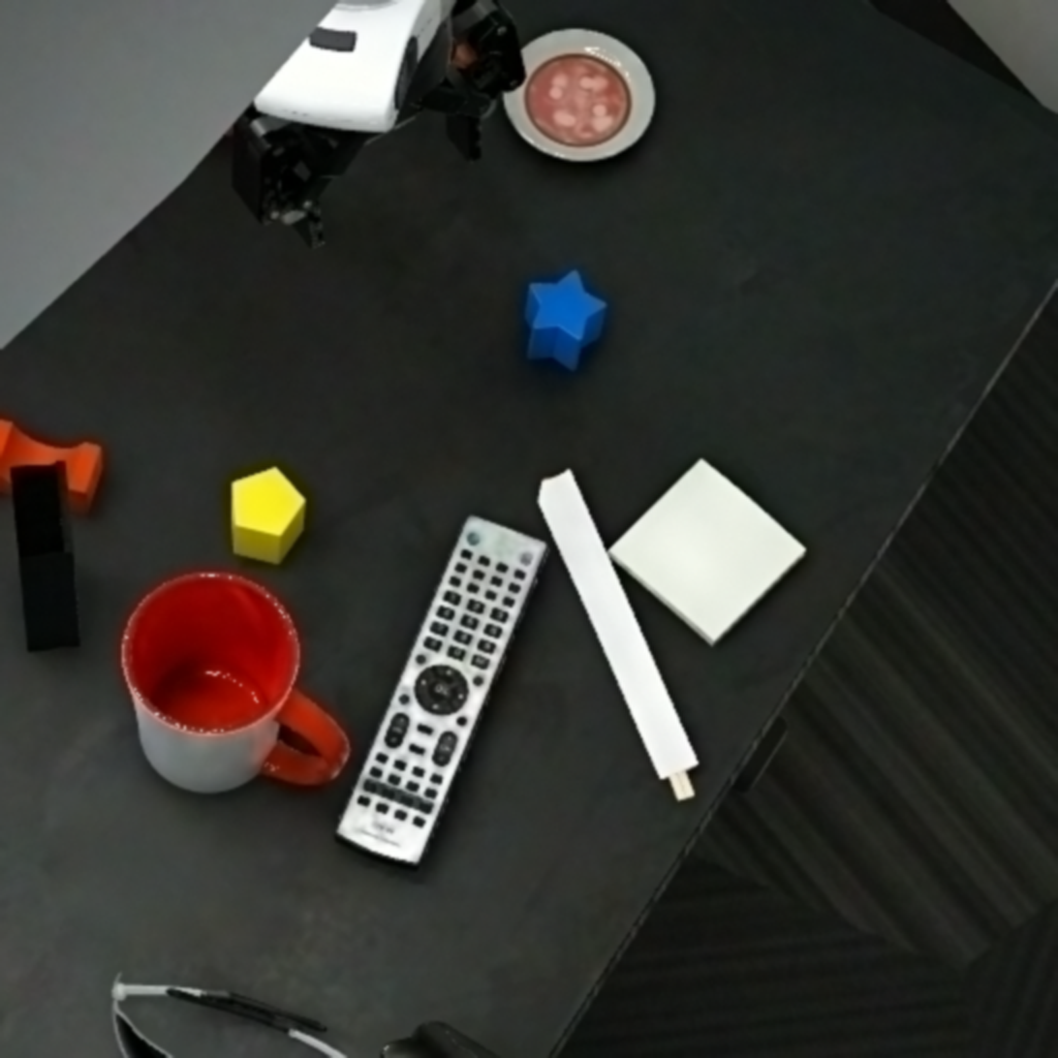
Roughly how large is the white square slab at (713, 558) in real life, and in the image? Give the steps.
Real size ≈ 7.9 cm
Opposite edges: (657, 502), (756, 601)
Apparent size = √((756 - 657)² + (601 - 502)²) = 140 px
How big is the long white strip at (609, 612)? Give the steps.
Real size ≈ 20.1 cm
Opposite edges: (550, 477), (691, 797)
Apparent size = √((691 - 550)² + (797 - 477)²) = 350 px
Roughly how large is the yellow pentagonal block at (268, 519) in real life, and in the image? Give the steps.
Real size ≈ 5.2 cm
Opposite edges: (268, 469), (268, 561)
Apparent size = 561 - 469 = 92 px
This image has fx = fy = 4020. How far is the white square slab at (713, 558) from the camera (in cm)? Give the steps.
Depth = focal length × real size / apparent size = 4020 × 7.9 / 140 = 226.8 cm
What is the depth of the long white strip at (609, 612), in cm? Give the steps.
Depth = focal length × real size / apparent size = 4020 × 20.1 / 350 = 230.9 cm
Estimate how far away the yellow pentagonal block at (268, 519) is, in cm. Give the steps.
Depth = focal length × real size / apparent size = 4020 × 5.2 / 92 = 227.2 cm
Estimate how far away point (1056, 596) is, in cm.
315.4
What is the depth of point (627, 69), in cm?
234.4
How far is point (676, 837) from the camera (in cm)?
216.0
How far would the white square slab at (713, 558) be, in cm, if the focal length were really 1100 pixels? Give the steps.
Depth = focal length × real size / apparent size = 1100 × 7.9 / 140 = 62.1 cm
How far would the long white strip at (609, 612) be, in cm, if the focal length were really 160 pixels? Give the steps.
Depth = focal length × real size / apparent size = 160 × 20.1 / 350 = 9.2 cm
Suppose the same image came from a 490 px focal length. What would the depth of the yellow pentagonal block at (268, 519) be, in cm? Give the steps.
Depth = focal length × real size / apparent size = 490 × 5.2 / 92 = 27.7 cm
